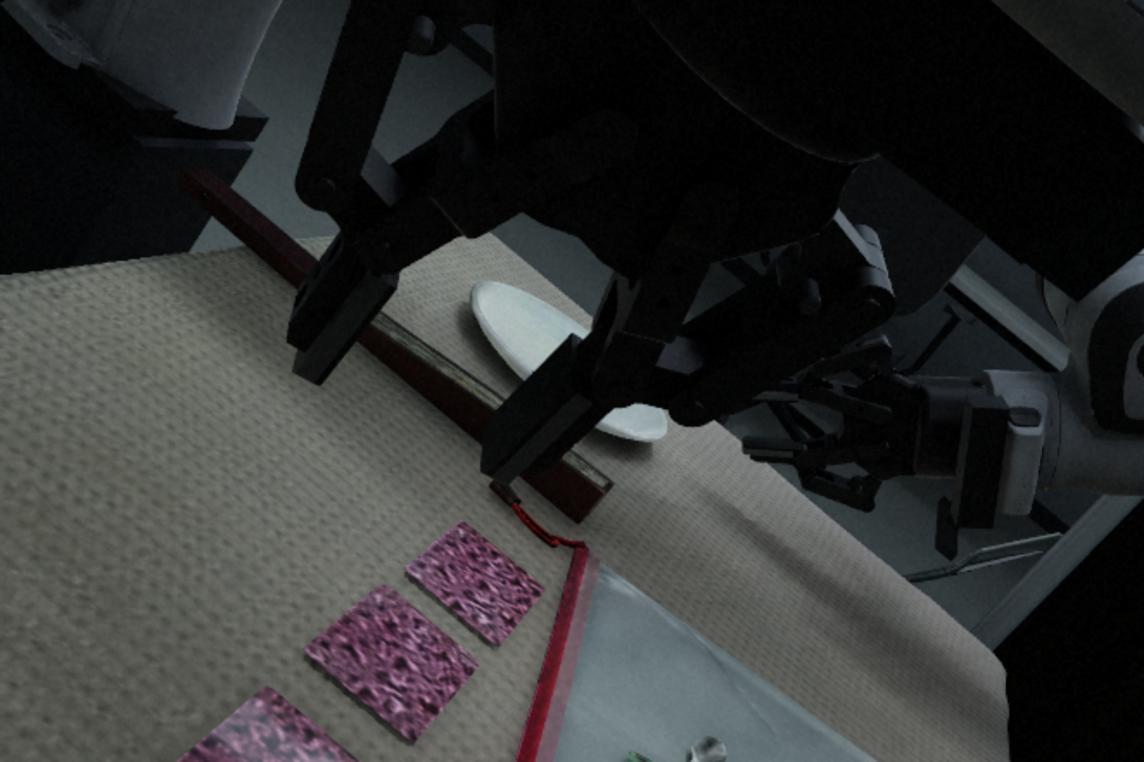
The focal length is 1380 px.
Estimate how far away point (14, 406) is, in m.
0.560
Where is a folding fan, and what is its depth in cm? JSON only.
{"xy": [446, 379], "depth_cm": 83.1}
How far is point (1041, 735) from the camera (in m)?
1.473
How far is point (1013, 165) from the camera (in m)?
0.206
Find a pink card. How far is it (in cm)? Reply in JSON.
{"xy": [425, 679], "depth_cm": 58.8}
